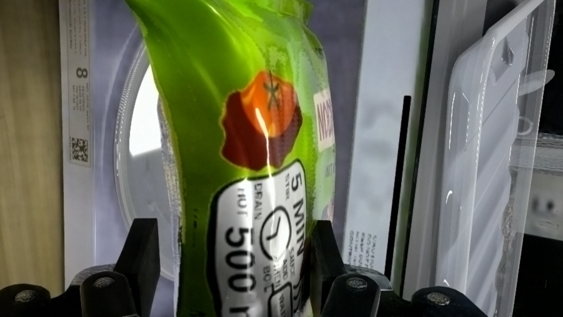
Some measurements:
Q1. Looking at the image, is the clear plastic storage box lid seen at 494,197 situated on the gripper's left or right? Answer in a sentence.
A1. Relative to my fingers, the clear plastic storage box lid seen at 494,197 is on my right.

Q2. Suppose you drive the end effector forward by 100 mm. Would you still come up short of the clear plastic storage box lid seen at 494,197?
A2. Yes.

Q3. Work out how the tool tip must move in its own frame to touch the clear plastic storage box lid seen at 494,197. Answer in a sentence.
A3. In the end effector's frame, the offset from the fingertips to the clear plastic storage box lid seen at 494,197 is 182 mm to the right, 64 mm down and 187 mm forward.

